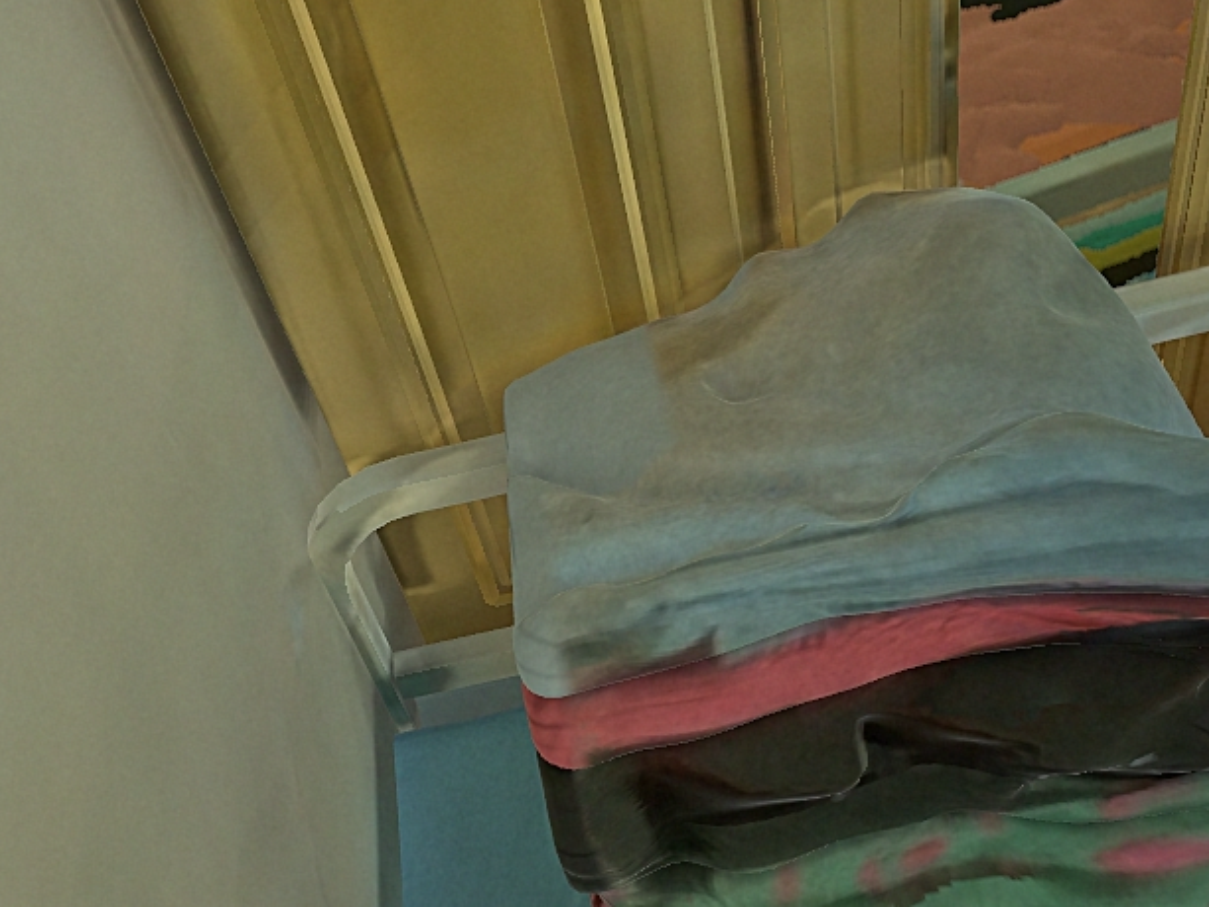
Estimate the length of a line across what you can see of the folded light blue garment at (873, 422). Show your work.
True size: about 30.8 cm
Endpoints: (506, 474), (1171, 380)
Apparent size = sqrt((1171 - 506)^2 + (474 - 380)^2) = 672 px
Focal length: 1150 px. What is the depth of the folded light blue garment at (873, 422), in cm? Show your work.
Distance = focal length * true size / apparent size = 1150 * 30.8 / 672 = 52.7 cm
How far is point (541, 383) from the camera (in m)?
0.65
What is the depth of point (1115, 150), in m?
0.65
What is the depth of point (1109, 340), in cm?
46.8
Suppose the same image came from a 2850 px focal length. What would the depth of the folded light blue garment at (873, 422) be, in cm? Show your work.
Distance = focal length * true size / apparent size = 2850 * 30.8 / 672 = 130.6 cm
